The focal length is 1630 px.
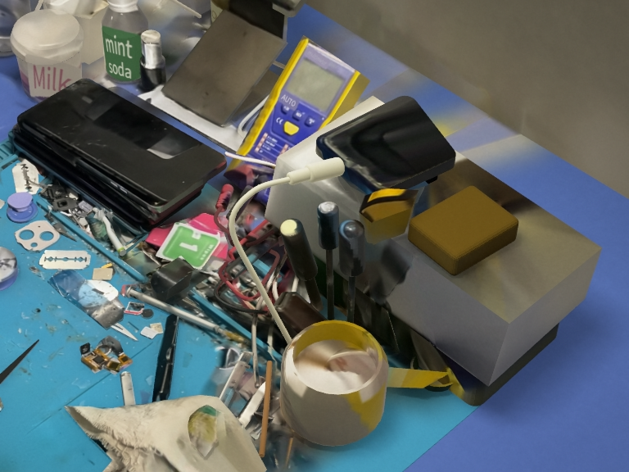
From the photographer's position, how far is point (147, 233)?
1.512 meters

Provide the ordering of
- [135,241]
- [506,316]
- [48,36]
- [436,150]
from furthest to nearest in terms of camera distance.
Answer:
[48,36], [135,241], [436,150], [506,316]

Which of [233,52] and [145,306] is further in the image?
[233,52]

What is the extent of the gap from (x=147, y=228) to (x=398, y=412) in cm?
30.4

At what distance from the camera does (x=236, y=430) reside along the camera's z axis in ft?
4.363

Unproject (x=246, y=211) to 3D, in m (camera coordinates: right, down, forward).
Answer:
(-0.065, -0.024, 1.543)

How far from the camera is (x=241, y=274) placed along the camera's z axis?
1478 mm

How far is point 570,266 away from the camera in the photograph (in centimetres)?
134.4

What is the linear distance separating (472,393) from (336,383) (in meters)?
0.122

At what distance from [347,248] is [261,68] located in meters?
0.358

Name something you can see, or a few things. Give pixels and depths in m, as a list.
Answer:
- blue-purple disc [32,211]: 1.533 m
- dark grey rectangular slab [255,29]: 1.661 m
- screwdriver [331,230]: 1.350 m

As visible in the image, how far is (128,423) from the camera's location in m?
1.342

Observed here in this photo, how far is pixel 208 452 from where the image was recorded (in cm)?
131.9

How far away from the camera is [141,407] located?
1354 mm

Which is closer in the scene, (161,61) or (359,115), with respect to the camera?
(359,115)

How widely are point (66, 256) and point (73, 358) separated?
4.87 inches

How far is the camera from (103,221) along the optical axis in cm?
151.0

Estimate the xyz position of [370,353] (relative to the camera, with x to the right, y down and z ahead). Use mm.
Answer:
(46, 97, 1344)
